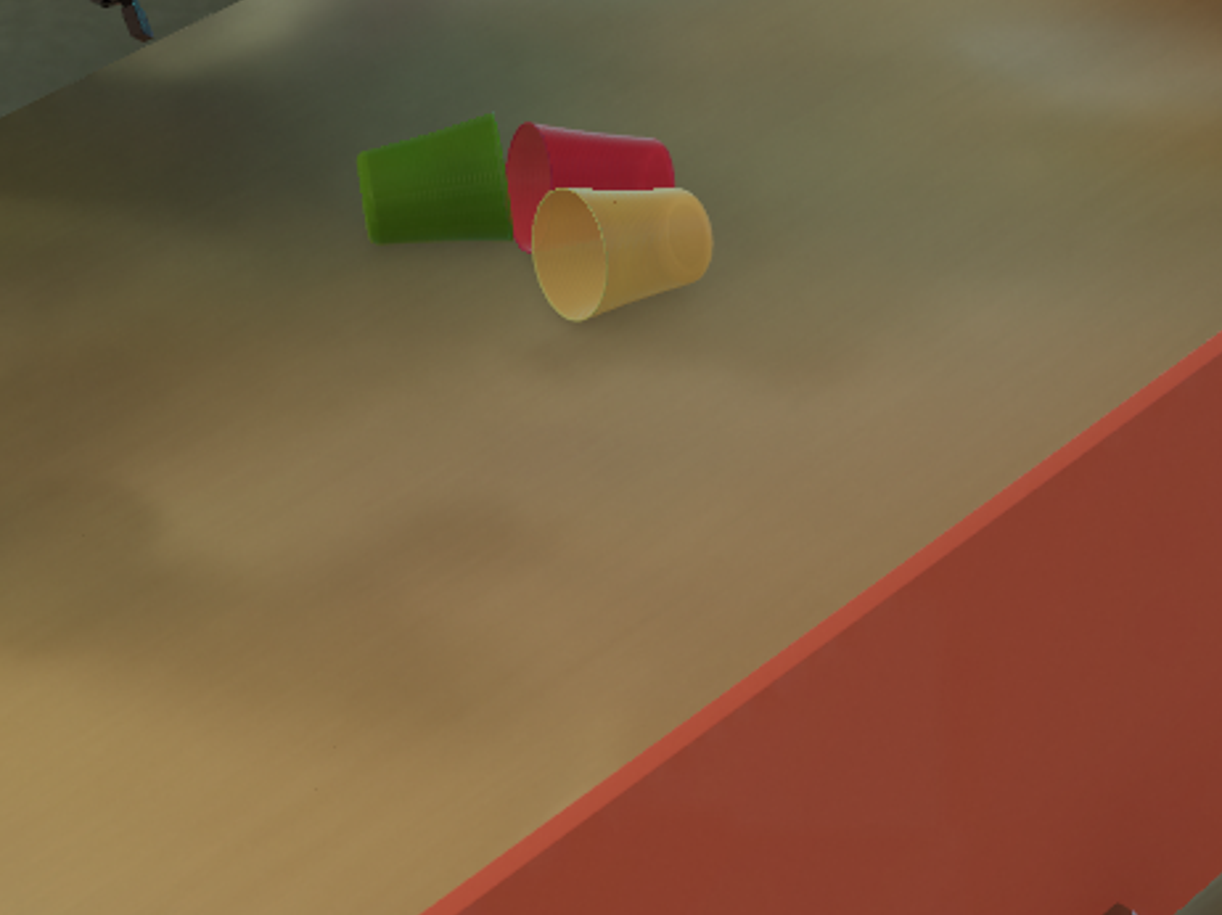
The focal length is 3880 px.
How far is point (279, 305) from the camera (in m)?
2.159
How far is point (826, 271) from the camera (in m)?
2.192
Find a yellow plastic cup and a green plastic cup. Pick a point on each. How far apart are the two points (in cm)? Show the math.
Yellow plastic cup: pixel (630, 228), depth: about 211.6 cm
Green plastic cup: pixel (437, 175), depth: about 217.1 cm
Offset across the image: about 10.9 cm
Depth offset = 217.1 - 211.6 = 5.5 cm
Total distance = sqrt(offset across the image^2 + depth offset^2) = sqrt(10.9^2 + 5.5^2) = 12.2 cm
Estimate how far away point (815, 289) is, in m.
2.176
